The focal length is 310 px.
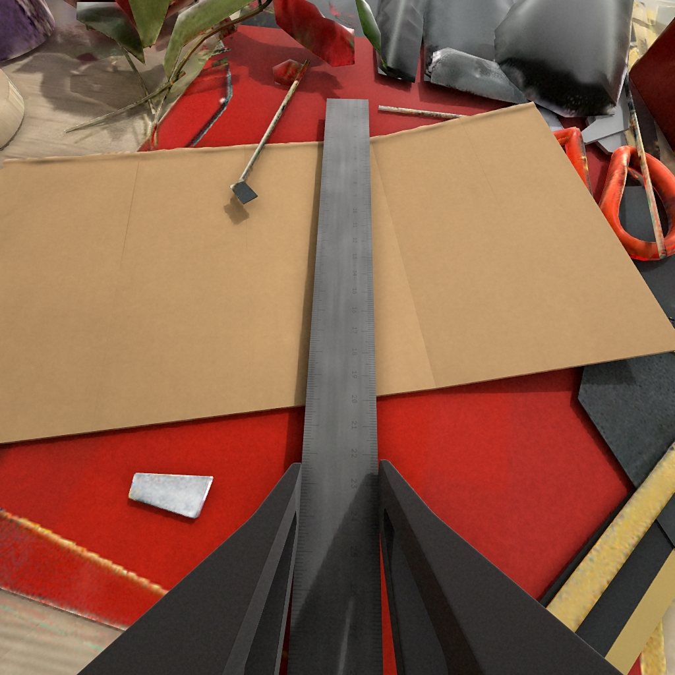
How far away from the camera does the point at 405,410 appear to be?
0.13 m

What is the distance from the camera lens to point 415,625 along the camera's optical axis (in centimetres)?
7.7

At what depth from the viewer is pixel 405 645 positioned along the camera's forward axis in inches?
2.94

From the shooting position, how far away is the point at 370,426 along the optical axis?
117 mm

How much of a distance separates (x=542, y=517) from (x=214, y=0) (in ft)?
1.09

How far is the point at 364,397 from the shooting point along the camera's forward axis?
122 millimetres

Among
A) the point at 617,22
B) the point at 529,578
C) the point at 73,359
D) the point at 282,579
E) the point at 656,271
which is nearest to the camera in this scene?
the point at 282,579

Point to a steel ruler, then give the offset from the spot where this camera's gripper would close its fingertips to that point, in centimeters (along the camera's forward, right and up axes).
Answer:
(349, 560), offset (-1.0, 0.3, -2.3)

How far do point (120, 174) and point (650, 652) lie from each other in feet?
1.04

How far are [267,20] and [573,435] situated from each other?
37.5 cm

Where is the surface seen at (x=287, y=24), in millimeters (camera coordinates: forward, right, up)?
(209, -34, 211)

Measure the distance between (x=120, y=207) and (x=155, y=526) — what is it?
16.0 cm

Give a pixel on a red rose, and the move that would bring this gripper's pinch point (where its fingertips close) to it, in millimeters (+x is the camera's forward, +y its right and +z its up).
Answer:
[292,18], offset (96, -31, 261)

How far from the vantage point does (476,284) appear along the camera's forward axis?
0.15 metres

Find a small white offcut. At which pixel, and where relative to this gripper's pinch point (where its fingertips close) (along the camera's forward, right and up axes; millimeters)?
(186,494), offset (6, -57, -10)

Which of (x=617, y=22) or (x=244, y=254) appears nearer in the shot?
(x=244, y=254)

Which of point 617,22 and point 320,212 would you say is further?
point 617,22

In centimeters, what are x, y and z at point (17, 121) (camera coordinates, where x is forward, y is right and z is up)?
(20.0, -20.7, 14.0)

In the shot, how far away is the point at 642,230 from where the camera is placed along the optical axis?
176 millimetres

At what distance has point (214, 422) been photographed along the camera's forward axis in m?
0.13
